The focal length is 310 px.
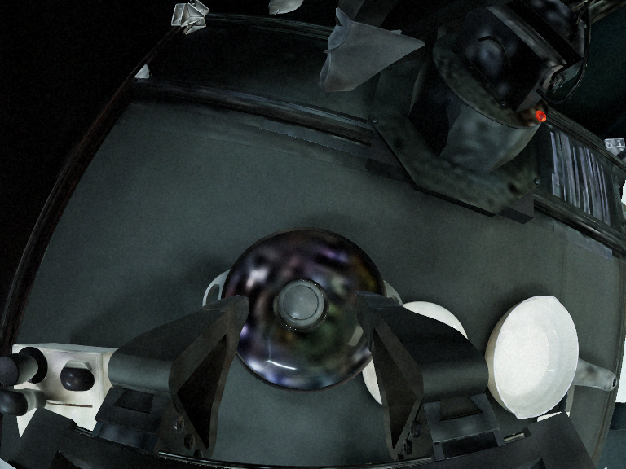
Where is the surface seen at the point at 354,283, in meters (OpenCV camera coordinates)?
(0.027, 0.033, 0.202)

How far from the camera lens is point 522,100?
0.192 meters

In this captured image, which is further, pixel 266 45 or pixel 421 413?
pixel 266 45

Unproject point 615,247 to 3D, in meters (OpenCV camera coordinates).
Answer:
(0.423, 0.018, 0.283)

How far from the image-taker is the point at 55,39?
205 millimetres

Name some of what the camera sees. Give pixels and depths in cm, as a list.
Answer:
- white frying pan (531, 329): 25.3 cm

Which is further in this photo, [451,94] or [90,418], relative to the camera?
[451,94]

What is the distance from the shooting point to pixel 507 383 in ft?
0.772

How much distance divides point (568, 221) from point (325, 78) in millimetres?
372

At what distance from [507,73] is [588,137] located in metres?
0.304

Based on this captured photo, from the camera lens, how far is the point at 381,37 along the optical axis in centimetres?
7.8

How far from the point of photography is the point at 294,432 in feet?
0.744

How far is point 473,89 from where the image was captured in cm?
21.1

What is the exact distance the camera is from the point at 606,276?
27.3 centimetres

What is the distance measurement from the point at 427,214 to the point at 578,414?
1.009ft

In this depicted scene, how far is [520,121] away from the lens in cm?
20.3

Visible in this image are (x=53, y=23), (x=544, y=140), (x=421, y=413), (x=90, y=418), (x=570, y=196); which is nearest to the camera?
(x=421, y=413)

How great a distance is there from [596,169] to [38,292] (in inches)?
31.06
